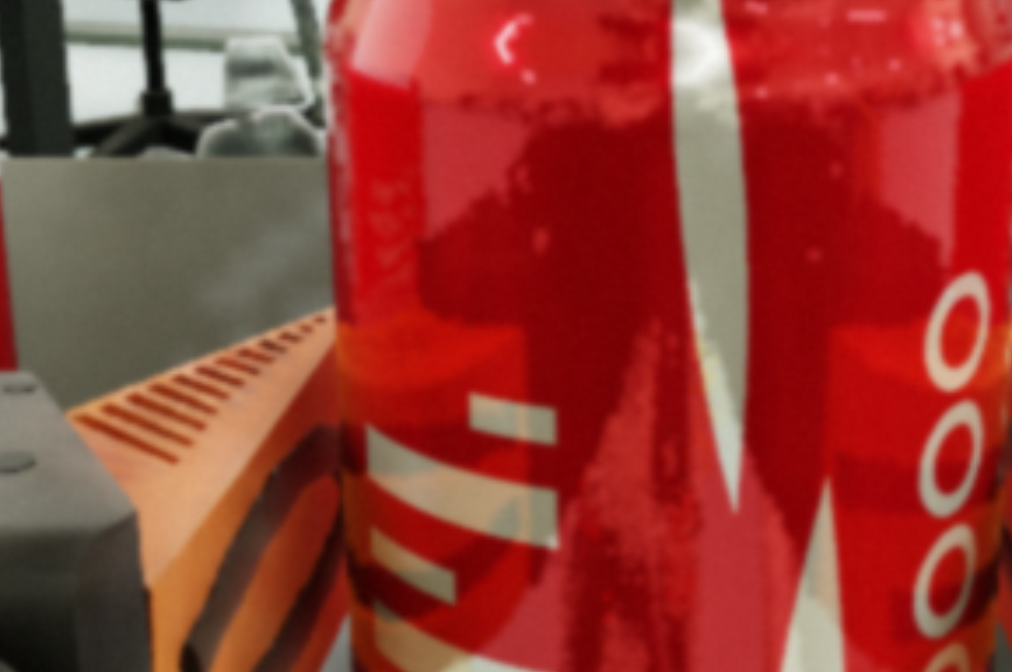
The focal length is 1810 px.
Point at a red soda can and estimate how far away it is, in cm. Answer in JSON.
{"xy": [807, 166], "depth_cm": 12.0}
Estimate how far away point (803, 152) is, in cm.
12.0
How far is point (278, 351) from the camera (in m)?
0.153
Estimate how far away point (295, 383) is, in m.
0.146
